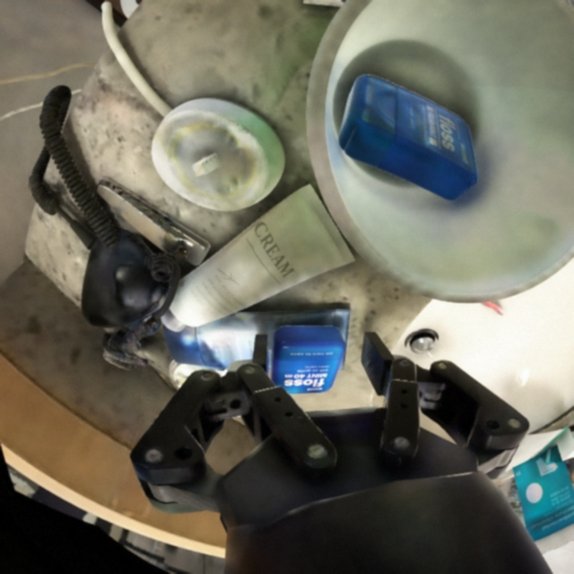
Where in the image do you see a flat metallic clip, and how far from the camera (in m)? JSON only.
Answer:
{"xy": [184, 239], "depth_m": 0.152}

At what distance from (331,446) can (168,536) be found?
0.211m

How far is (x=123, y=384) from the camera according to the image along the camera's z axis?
213mm

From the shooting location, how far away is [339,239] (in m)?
0.143

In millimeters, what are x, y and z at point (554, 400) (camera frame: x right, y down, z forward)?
(434, 184, 311)

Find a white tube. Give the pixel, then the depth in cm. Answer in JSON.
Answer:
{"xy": [256, 272], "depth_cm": 14.1}

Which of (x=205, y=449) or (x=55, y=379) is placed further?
(x=55, y=379)

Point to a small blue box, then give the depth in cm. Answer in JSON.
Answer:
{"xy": [311, 364], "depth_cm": 16.7}

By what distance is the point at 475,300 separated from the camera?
60 mm

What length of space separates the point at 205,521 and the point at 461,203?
29.0 cm

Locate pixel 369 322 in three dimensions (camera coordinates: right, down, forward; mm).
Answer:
(52, 23, 182)

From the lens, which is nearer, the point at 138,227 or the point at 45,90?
the point at 138,227

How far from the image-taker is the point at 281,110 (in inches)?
4.53

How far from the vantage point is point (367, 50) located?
0.085 meters

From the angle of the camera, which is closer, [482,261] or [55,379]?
[482,261]

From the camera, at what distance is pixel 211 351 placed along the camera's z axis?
0.594 ft

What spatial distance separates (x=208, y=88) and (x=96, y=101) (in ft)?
0.223

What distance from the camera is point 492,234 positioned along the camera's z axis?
0.239ft

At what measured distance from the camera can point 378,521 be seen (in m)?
0.035

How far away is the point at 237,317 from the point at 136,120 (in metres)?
0.128
